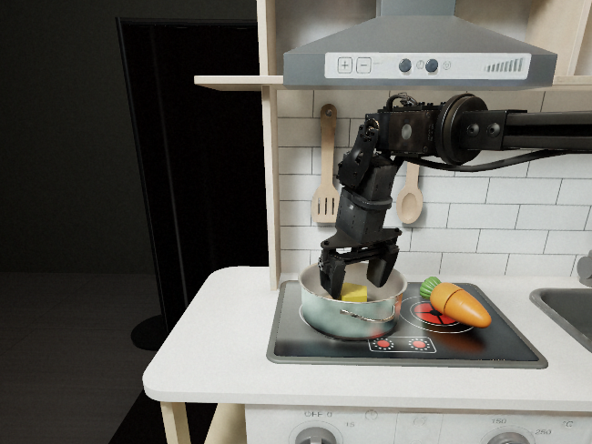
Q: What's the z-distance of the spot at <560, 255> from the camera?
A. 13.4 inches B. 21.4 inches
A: B.
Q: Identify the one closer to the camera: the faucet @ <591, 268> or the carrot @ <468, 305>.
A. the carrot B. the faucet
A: A.
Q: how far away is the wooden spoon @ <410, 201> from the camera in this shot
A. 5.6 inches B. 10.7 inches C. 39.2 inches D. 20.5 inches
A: D.
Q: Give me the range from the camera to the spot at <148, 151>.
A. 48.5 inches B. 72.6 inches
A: A.
